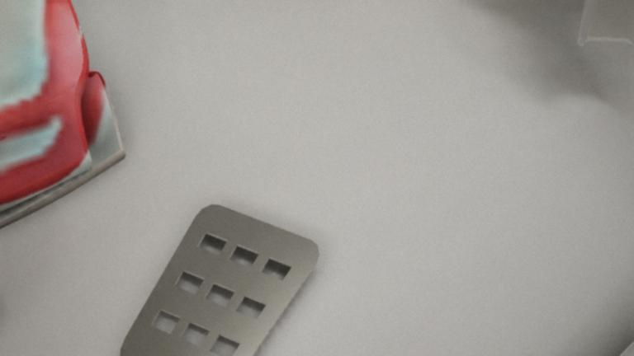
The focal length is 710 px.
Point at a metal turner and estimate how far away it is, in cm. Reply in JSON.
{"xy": [243, 227], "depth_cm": 17.1}
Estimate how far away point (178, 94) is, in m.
0.207
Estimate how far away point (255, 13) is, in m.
0.231
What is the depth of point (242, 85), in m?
0.211
